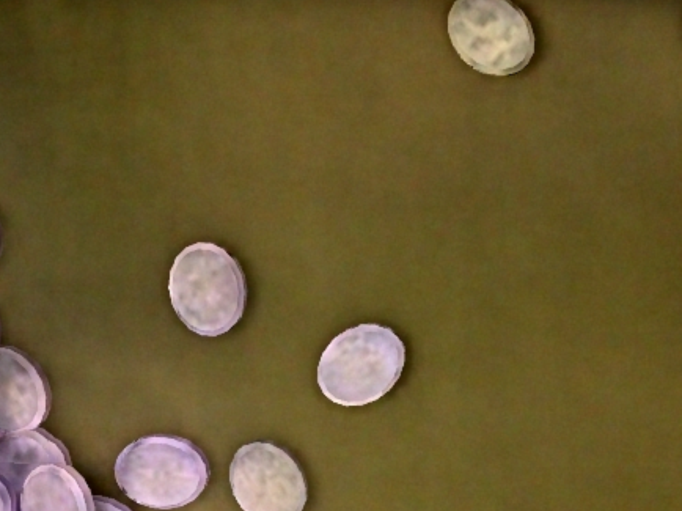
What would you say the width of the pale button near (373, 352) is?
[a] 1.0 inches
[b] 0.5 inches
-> [b] 0.5 inches
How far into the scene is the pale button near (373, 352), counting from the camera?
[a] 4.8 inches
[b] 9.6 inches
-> [a] 4.8 inches
